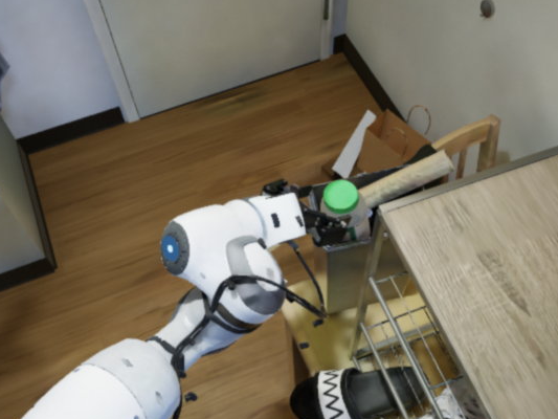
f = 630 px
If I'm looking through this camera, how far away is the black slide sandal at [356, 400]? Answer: 133 centimeters
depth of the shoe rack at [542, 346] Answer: 77 centimeters
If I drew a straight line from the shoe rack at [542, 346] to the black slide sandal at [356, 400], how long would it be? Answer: 63 centimeters
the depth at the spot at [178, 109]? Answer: 281 centimeters
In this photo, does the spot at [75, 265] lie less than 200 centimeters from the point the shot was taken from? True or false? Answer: false
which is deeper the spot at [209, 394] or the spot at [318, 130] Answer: the spot at [318, 130]
